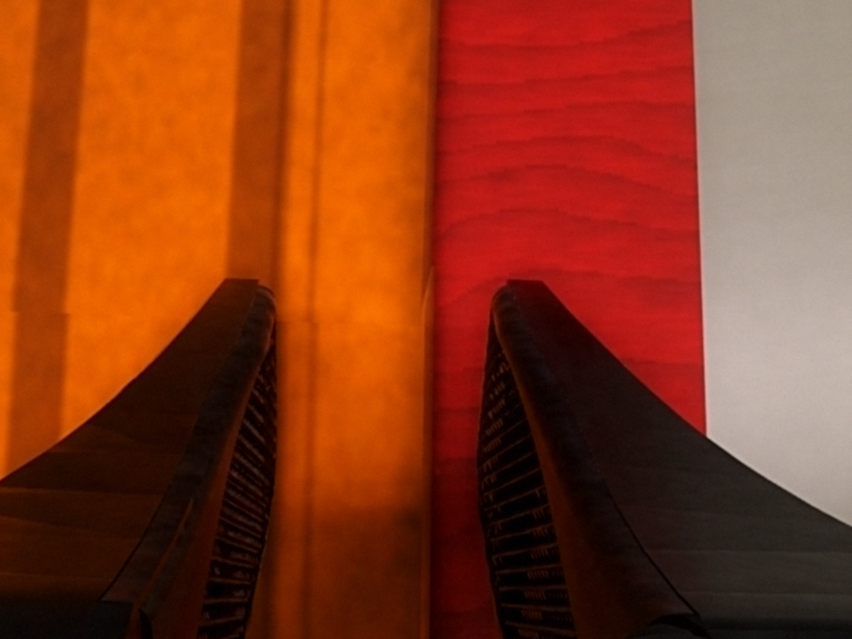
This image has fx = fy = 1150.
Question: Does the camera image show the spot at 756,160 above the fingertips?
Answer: Yes.

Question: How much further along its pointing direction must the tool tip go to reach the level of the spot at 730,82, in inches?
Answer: Ignoring sideways offset, the spot at 730,82 is ahead of the fingertips along the tool axis by 5.4 inches.

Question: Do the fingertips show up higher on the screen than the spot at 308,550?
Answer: Yes.

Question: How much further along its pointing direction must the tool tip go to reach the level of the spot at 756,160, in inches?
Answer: Ignoring sideways offset, the spot at 756,160 is ahead of the fingertips along the tool axis by 4.9 inches.

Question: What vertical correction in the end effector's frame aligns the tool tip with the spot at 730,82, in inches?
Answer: The up/down offset of the spot at 730,82 from the tool axis, in the end effector's frame, is 0.6 inches down.

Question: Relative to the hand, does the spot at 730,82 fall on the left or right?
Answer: In the photo, the spot at 730,82 is found to the right of the gripper.

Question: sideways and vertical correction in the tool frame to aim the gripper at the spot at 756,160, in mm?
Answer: To center the spot at 756,160 on the tool axis, the gripper moves 83 millimeters right and 30 millimeters down.

